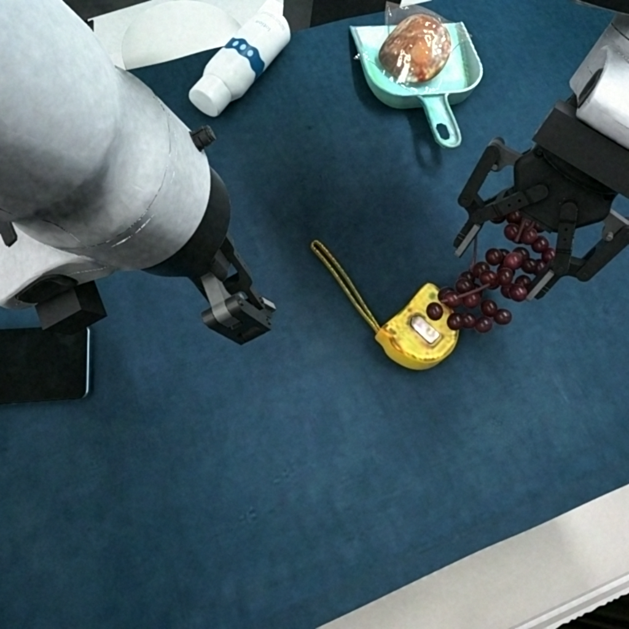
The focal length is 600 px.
Operator: What's the camera's distance to the white bottle @ (261,51)? Measure in cm. Number only.
Robot: 66.8
Operator: What's the camera's distance to the yellow tape measure @ (433,338)? Measure in cm. Number only.
Robot: 58.1
Operator: What's the camera's distance to the bread @ (404,59)? Measure in cm. Number only.
Robot: 69.9
Operator: What's the camera's distance to the surface at (379,234)? Measure in cm. Number only.
Robot: 65.3
Operator: What's the camera's distance to the surface at (174,585)? Measure in cm. Number only.
Robot: 51.9
Operator: What's the camera's distance to the surface at (255,536)? Measure in cm. Number only.
Robot: 53.9
Operator: depth from camera for the surface at (98,149)
Measure in cm. Number only.
Robot: 22.3
